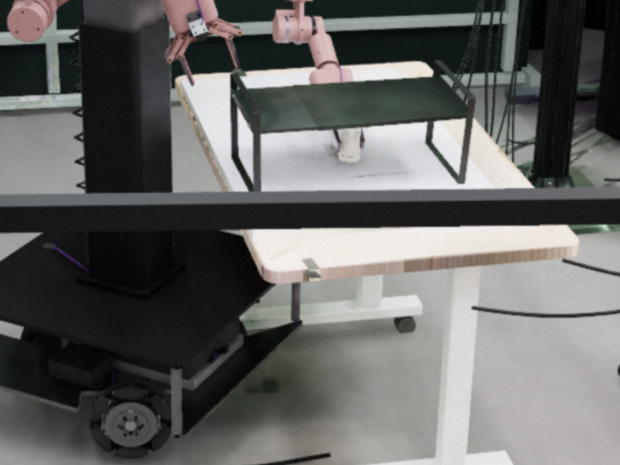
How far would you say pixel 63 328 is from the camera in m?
3.31

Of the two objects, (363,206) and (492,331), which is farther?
(492,331)

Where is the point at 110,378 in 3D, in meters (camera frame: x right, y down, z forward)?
(-0.421, 0.308, 3.467)

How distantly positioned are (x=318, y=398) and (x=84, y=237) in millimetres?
641

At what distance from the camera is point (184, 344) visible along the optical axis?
3.27 m

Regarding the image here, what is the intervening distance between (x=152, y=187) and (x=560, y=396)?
1078mm

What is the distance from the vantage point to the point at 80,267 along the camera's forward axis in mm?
3556

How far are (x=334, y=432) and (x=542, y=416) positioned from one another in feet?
1.56

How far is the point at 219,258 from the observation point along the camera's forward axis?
3.61 m

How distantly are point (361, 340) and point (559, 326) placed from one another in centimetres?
50.1

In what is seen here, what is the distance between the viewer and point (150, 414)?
3400mm

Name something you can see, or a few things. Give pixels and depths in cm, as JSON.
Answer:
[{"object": "silver metal shaker canister", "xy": [351, 153], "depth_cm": 328.1}, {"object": "black metal shelf stand", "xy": [326, 116], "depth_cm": 312.5}]

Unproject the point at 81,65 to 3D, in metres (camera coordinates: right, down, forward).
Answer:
(-0.456, -0.334, 3.283)

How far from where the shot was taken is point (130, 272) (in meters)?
3.44

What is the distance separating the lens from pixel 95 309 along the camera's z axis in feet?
11.12

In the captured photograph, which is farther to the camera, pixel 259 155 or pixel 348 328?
pixel 348 328

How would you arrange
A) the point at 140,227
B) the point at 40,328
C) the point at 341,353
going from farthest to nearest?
1. the point at 341,353
2. the point at 40,328
3. the point at 140,227

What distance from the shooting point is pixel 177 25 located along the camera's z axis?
293.0cm
